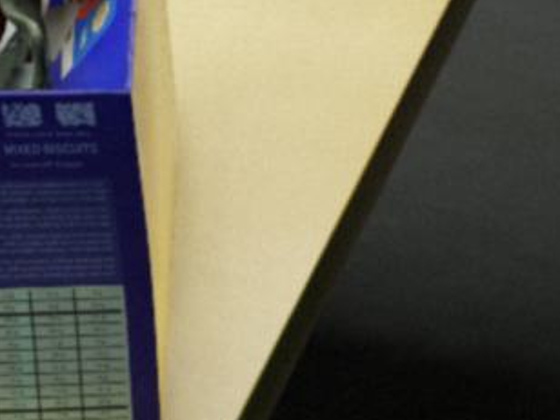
Operator: What is the true 3D distance from pixel (551, 306) to pixel (444, 4)? I need it in metres. No need to be exact.
Robot: 0.9 meters.
Operator: What distance separates pixel (444, 4) from the camera? I need it in metres. No need to be exact.
Robot: 2.0 meters.
Operator: In this picture, how far from the camera is pixel (340, 153)? I need it in metres. No need to be exact.
Robot: 1.9 meters.
Operator: How much is the distance from pixel (340, 153) to pixel (384, 311)? I need it in metres. No need to be exact.
Robot: 1.0 meters.
Operator: What is the distance between pixel (324, 106) and pixel (131, 115), measured point to point? I need it in metres. No need to be exact.
Robot: 0.4 meters.
Operator: Is pixel (384, 311) less than 7 meters away from where the picture was taken?
Robot: Yes.
